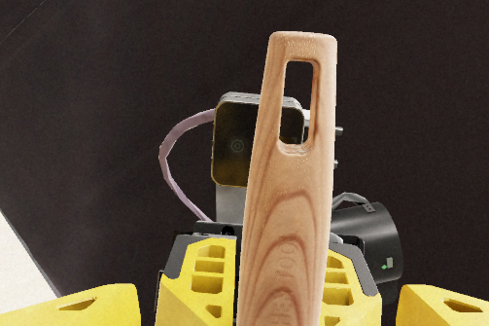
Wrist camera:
| approach-axis distance from the fingertips to the wooden handled utensil at <269, 289> | 13 mm. |
| forward gap from the jaw tips along the gripper's axis to the point at <261, 316> | 11 mm. |
| the point at <298, 303> along-axis offset from fingertips | 12 mm. |
| Cam-frame fingertip up/down to face the point at <261, 316> | Down. |
| sideways move to the wooden handled utensil at <269, 289> | Right: 1 mm. |
